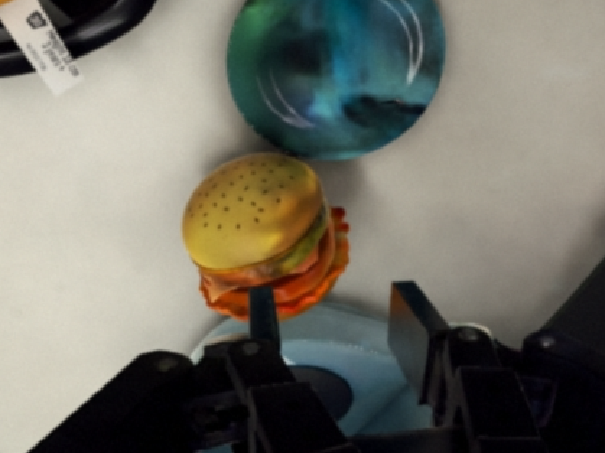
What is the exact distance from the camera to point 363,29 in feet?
0.827

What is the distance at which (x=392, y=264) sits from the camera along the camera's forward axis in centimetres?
34.4

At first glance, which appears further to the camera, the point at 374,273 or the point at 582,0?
the point at 374,273

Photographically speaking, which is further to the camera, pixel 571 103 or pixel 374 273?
pixel 374 273

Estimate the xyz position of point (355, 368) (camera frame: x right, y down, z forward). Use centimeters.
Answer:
(3.3, 8.4, 33.2)

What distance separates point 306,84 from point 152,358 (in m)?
0.177

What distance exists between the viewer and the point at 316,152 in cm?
27.9

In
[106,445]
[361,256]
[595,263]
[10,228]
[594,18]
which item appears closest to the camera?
[106,445]

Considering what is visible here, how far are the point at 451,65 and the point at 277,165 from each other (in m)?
0.103

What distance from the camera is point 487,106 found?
0.289 m

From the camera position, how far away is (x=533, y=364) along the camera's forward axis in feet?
0.402

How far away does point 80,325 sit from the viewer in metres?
0.342

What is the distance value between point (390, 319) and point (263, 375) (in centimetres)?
6.9

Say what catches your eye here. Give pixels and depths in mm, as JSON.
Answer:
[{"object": "toy hamburger", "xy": [243, 207], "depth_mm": 239}, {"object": "teal plate", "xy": [309, 28], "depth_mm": 247}]

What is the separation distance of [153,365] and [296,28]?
17.9cm

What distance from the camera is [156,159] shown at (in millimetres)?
281

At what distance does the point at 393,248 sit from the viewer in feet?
1.106

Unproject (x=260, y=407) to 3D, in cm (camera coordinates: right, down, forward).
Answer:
(-0.7, 3.1, 9.5)
